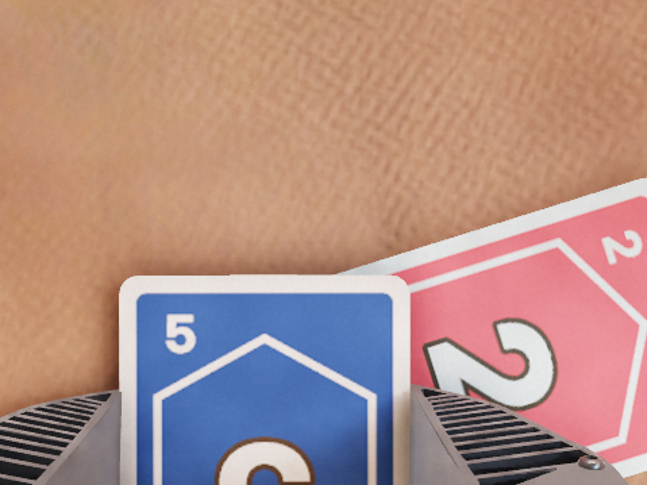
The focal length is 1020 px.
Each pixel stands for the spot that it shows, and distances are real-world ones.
Q1. I'm wondering how far the spot at (643, 146) is from the spot at (46, 424).
A1. roughly 12.3 cm

Q2. The spot at (590, 341) is it farther from camera than the spot at (46, 424)? Return a boolean.
A2. true

Q3. How far is the spot at (319, 97) from me, looking through this camera?
A3. roughly 20.1 cm

Q4. What's the z-distance of the spot at (616, 124) from the camera?
A4. roughly 20.2 cm

